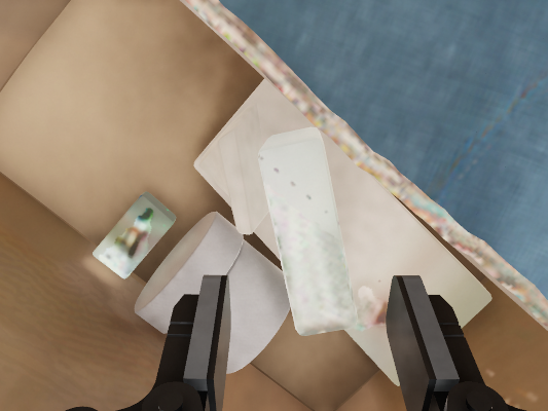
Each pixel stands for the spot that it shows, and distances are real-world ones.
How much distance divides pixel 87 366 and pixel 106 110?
11.0cm

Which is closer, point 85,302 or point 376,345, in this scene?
point 85,302

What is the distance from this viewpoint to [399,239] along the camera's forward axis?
0.750ft

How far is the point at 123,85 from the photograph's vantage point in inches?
9.20

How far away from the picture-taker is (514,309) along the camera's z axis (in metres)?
0.226

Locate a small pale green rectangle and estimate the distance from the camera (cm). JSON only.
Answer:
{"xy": [148, 230], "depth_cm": 24.1}

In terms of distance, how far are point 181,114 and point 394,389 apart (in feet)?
0.527

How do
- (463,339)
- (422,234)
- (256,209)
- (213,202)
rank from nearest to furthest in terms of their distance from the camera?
(463,339)
(256,209)
(422,234)
(213,202)

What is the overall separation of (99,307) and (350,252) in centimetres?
10.7

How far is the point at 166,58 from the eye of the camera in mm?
231

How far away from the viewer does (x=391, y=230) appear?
0.748ft

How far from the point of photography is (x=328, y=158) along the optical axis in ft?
0.731

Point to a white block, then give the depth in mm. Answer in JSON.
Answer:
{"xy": [301, 185], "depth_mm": 174}

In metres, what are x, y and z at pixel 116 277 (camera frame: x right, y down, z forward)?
(-0.072, 0.033, 0.244)

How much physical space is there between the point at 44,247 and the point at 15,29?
0.087m

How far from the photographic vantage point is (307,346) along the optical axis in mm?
267

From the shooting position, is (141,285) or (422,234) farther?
(141,285)

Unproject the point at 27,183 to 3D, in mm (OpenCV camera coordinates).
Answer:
(-114, -10, 245)

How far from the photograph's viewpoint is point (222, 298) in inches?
5.38
